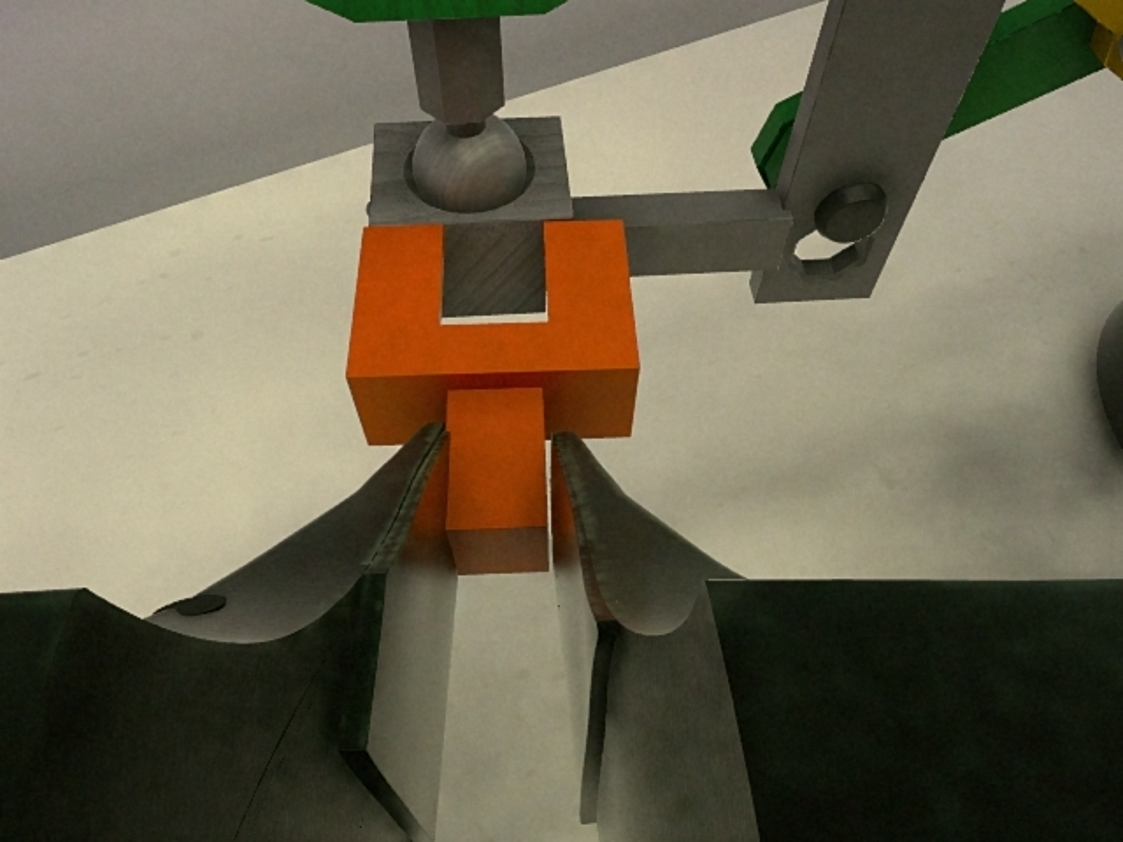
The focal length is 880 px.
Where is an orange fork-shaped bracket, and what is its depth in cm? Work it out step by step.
Location: (460, 371)
Edges: (354, 402), (636, 394)
Size in pixels = sqrt((636 - 354)**2 + (402 - 394)**2) = 282 px
Real size ~ 4.8 cm
Depth = focal length * real size / size in pixels = 880 * 4.8 / 282 = 15.0 cm
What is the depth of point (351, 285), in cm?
35.7
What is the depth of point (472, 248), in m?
0.17
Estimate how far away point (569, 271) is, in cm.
15.5
